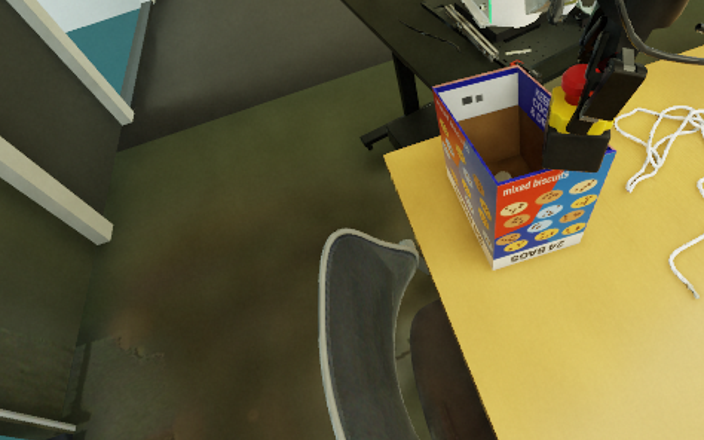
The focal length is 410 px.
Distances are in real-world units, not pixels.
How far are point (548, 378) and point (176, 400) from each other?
1.660 metres

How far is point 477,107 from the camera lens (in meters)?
0.708

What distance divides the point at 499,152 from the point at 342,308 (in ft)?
1.571

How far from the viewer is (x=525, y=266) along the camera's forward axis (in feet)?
2.265

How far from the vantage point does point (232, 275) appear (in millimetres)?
2088

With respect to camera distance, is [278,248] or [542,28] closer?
[542,28]

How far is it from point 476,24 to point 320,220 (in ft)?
4.346

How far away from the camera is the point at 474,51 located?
1.021 metres

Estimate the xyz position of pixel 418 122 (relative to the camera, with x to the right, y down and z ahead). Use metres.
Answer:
(0.344, -0.499, 2.056)

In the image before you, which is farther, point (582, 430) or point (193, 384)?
point (193, 384)

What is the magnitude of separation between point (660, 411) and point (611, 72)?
478mm

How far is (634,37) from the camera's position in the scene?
10.37 inches

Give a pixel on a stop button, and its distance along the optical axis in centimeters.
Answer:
[572, 152], 44.1 centimeters

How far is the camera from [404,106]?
2.175 metres

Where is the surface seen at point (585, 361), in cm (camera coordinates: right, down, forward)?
(34.7, 20.9, 58.4)

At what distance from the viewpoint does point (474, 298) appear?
0.683m

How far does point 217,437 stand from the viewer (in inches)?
65.28

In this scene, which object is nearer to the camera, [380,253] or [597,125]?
[597,125]
